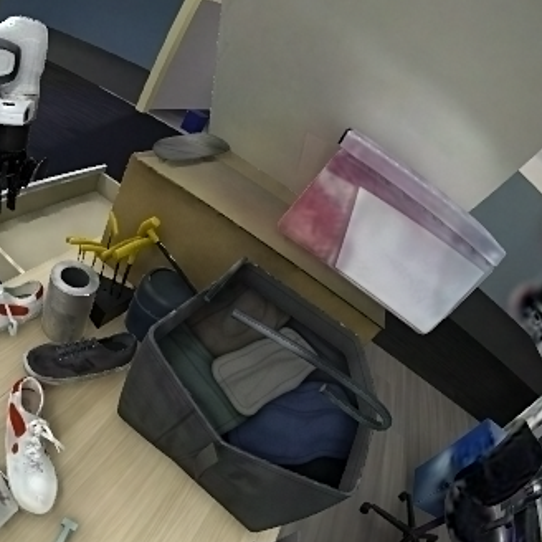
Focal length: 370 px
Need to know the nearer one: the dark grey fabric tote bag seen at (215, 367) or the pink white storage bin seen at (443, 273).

the dark grey fabric tote bag

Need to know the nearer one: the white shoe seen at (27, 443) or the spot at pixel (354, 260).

the white shoe seen at (27, 443)

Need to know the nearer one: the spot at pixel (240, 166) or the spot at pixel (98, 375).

the spot at pixel (98, 375)

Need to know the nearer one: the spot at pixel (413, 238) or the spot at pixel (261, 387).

the spot at pixel (261, 387)

